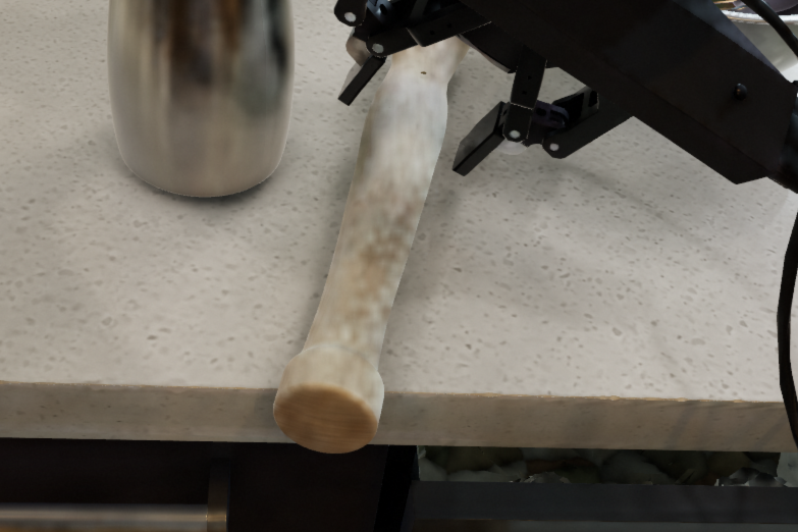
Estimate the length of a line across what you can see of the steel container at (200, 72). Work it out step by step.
Real span ≈ 8.3 cm
Edges: (107, 72), (294, 72)
Span in the image = 294 - 107 = 187 px
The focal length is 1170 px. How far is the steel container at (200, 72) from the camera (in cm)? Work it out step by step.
Depth = focal length × real span / span in the image = 1170 × 8.3 / 187 = 51.9 cm
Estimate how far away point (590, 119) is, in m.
0.52
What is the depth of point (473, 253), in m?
0.55
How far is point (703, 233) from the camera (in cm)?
58.0
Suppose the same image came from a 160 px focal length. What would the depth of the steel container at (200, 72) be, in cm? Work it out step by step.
Depth = focal length × real span / span in the image = 160 × 8.3 / 187 = 7.1 cm
